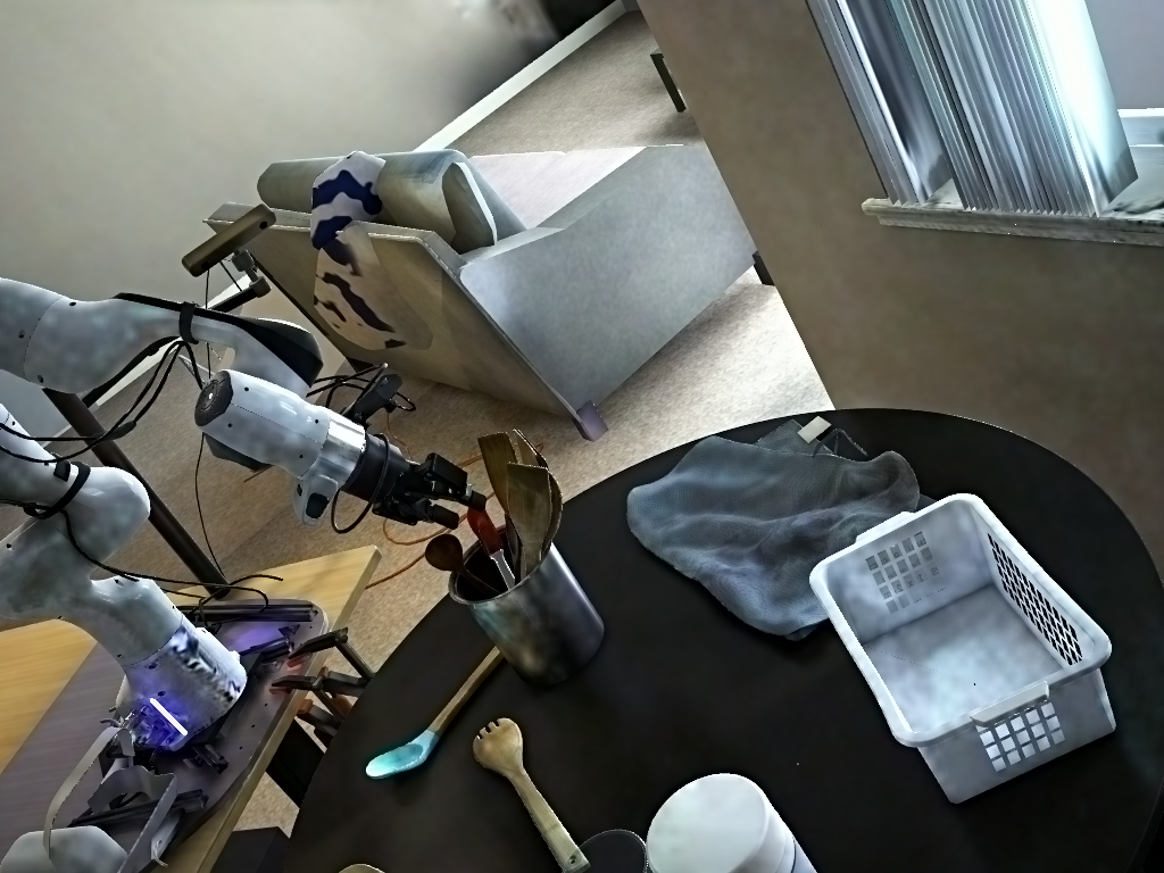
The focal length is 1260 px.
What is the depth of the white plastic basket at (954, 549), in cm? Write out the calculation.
Actual size ≈ 29.0 cm
Edges: (904, 511), (1043, 763)
Size in the image = √((1043 - 904)² + (763 - 511)²) = 288 px
Depth = focal length × actual size / size in the image = 1260 × 29.0 / 288 = 126.9 cm
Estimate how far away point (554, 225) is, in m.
3.453
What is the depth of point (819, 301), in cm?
221.4
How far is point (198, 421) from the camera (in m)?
1.411
